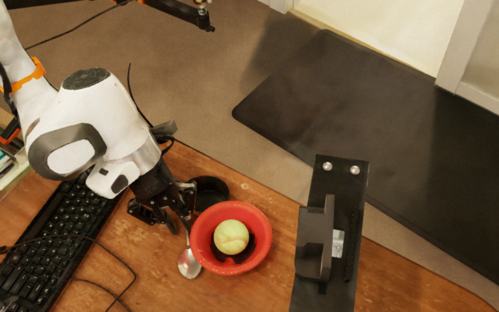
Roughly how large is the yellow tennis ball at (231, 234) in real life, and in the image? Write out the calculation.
Real span ≈ 6.2 cm
Endpoints: (231, 219), (231, 254)
Span in the image = 254 - 219 = 35 px
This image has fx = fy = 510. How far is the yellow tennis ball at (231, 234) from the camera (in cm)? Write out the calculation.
Distance = focal length * real span / span in the image = 510 * 6.2 / 35 = 90.3 cm
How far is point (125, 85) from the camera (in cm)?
228.7
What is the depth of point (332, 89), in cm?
220.0
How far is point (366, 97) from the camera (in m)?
2.166
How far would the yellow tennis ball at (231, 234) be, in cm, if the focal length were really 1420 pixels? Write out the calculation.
Distance = focal length * real span / span in the image = 1420 * 6.2 / 35 = 251.5 cm
